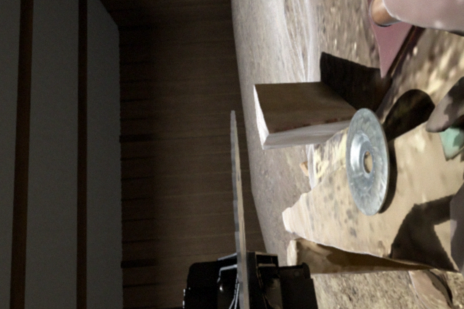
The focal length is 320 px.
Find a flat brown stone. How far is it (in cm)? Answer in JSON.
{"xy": [441, 305], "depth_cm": 88.9}
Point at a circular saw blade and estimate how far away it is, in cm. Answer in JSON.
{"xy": [241, 280], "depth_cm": 9.1}
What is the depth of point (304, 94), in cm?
47.7
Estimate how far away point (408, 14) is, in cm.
16.3
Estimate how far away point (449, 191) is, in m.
0.179
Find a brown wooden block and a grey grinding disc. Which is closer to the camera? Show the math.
Brown wooden block: pixel (278, 123), depth ~ 34.5 cm
Grey grinding disc: pixel (372, 188), depth ~ 26.3 cm
Comparison: 26.3 < 34.5
Answer: grey grinding disc
